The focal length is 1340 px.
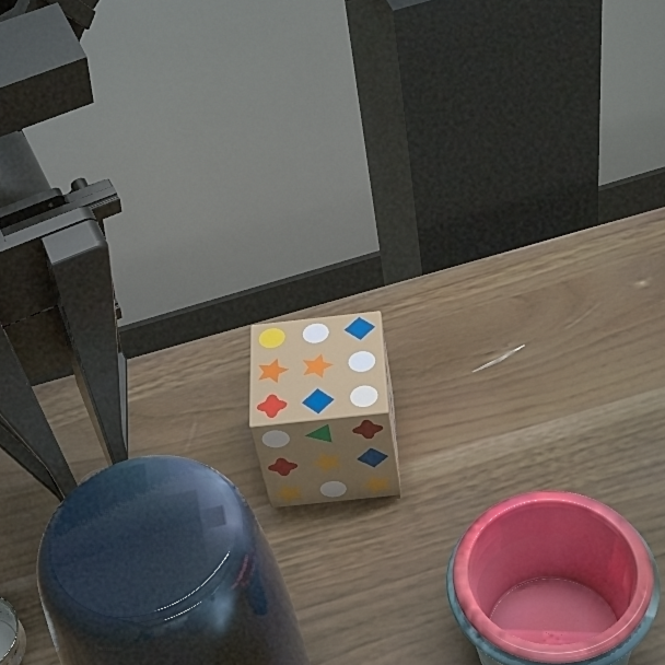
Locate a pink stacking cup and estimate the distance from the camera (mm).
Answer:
[555, 548], 521 mm

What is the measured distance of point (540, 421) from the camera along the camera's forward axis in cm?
59.4

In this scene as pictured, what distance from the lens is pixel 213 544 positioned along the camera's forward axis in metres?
0.426

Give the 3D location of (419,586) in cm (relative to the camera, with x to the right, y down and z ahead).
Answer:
(3.5, 10.3, 54.5)

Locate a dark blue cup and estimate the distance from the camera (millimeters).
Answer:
(165, 543), 428 millimeters

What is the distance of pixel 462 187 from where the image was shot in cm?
94.8

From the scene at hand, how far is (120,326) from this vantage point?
1759 mm

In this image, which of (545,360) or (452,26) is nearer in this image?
(545,360)

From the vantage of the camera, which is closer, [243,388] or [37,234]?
[37,234]

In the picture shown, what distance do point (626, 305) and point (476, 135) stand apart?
311 mm

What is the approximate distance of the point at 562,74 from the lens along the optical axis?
90.2 centimetres

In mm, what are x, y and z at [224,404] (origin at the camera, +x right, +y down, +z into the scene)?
(-50, 33, 624)

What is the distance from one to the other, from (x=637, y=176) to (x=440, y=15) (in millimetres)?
1048

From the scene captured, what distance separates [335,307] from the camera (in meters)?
0.657

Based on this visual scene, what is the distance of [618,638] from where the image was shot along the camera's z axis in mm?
462

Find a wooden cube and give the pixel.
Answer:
[327, 420]

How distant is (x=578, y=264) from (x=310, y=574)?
0.695 ft

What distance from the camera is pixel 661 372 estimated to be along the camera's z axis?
23.79 inches

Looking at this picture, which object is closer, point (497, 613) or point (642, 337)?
point (497, 613)

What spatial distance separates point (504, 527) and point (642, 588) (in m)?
0.058
